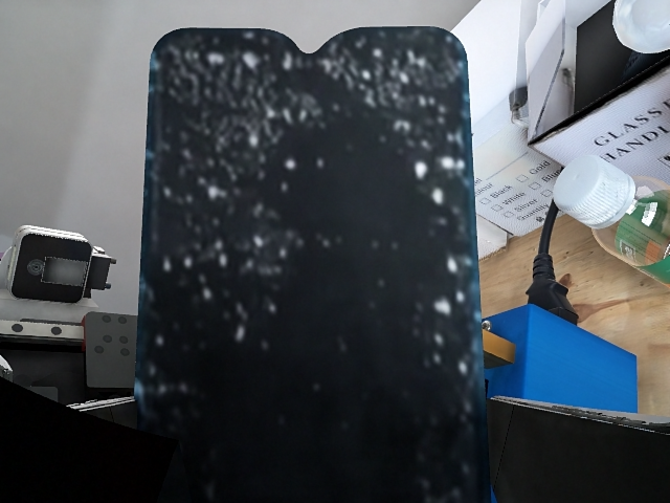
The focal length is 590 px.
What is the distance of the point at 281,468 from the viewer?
0.388 ft

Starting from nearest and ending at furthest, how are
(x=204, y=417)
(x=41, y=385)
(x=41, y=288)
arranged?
(x=204, y=417)
(x=41, y=385)
(x=41, y=288)

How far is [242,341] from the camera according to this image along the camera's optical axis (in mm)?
123

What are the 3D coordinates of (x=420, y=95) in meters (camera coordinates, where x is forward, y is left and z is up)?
(0.132, -0.019, 0.035)

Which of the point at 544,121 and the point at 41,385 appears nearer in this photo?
the point at 41,385

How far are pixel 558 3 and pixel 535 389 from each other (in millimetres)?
219

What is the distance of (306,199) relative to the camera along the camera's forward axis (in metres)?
0.128

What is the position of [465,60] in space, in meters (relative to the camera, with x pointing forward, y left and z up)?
(0.134, -0.030, 0.044)

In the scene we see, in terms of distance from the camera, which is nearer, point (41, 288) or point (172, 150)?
point (172, 150)

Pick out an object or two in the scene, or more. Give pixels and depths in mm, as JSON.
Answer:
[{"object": "black power cord", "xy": [546, 234], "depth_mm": 361}]

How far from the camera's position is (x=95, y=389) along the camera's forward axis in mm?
321

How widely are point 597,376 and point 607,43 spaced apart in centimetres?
21.3

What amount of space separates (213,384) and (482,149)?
324 millimetres

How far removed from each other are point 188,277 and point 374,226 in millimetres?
41

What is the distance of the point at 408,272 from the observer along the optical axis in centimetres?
12.5

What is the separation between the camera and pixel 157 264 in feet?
0.413

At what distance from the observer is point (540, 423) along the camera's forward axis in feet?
0.309

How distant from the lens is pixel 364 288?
0.125 metres
